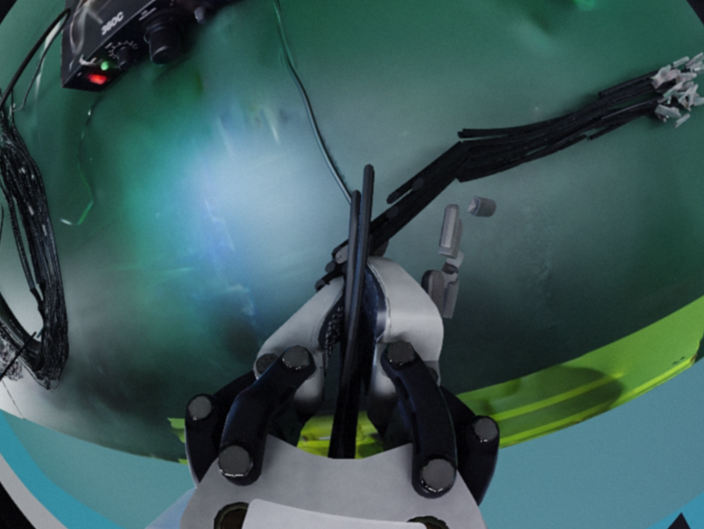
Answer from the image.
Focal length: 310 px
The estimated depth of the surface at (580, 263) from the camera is 201 millimetres.
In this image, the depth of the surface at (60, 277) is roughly 313 millimetres.
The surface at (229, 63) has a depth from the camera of 206 millimetres.
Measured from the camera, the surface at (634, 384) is 213 millimetres away.
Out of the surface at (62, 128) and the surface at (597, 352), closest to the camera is the surface at (597, 352).
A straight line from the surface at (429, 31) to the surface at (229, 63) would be 159 millimetres long.
